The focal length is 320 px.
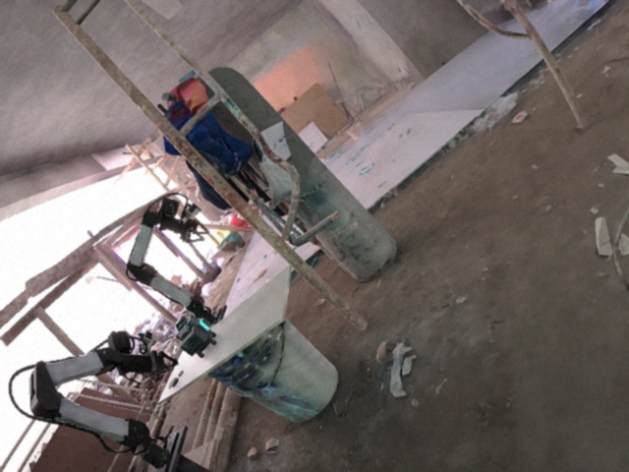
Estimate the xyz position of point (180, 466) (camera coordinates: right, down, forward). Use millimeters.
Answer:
(-366, 629, 677)

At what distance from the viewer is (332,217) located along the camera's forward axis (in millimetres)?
1132

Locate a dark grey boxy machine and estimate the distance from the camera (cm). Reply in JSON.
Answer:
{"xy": [192, 334], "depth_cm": 86.6}

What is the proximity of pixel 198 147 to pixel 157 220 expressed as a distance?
400 millimetres

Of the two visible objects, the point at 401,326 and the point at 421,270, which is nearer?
the point at 401,326

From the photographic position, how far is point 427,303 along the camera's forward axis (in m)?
1.002

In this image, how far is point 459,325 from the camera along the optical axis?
82.4 cm

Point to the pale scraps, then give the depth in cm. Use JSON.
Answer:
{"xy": [399, 354], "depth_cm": 90.0}

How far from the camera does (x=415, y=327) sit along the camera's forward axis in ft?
3.132

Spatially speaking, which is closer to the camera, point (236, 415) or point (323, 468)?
point (323, 468)

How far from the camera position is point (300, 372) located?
91.3 cm

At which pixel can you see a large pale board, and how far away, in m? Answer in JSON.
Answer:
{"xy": [241, 328], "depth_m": 0.887}

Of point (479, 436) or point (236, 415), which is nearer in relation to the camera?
point (479, 436)

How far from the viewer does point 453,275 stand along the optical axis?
3.293ft

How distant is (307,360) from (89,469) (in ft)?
5.562

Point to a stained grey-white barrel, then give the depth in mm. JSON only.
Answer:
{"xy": [270, 363], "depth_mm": 864}

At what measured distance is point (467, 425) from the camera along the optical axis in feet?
1.882

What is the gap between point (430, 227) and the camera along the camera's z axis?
4.395 ft

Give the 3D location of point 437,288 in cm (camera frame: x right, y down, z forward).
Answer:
(41.0, 17.5, 101.7)

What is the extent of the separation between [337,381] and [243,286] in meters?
1.759

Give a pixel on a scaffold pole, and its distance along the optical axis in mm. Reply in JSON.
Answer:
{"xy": [130, 92], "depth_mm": 847}

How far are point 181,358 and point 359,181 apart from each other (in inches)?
75.21
